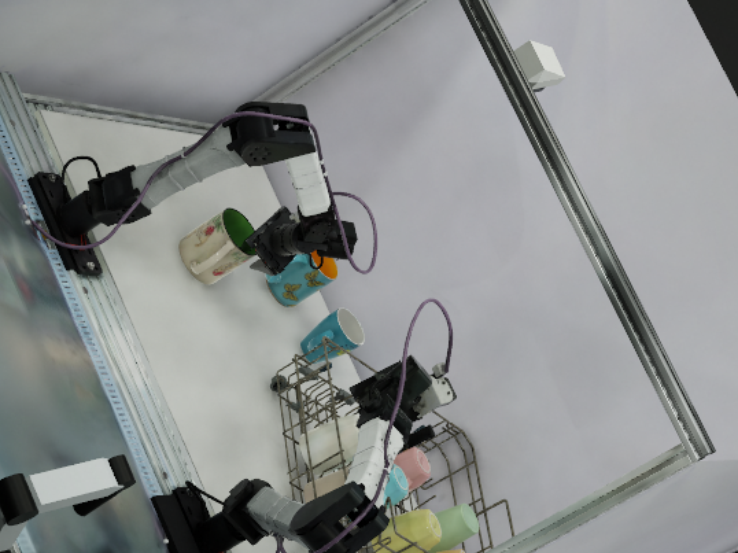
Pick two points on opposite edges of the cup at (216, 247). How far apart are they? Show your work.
True size ~ 14.9 cm
Edge pixels: (186, 268), (250, 225)
Apparent size = sqrt((250 - 186)**2 + (268 - 225)**2) = 77 px
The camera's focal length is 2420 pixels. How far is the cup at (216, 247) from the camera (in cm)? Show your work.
Depth = focal length * true size / apparent size = 2420 * 14.9 / 77 = 468.3 cm
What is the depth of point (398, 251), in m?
4.774
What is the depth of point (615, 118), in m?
4.555
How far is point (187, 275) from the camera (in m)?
4.445
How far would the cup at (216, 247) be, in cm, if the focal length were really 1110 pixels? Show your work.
Depth = focal length * true size / apparent size = 1110 * 14.9 / 77 = 214.8 cm
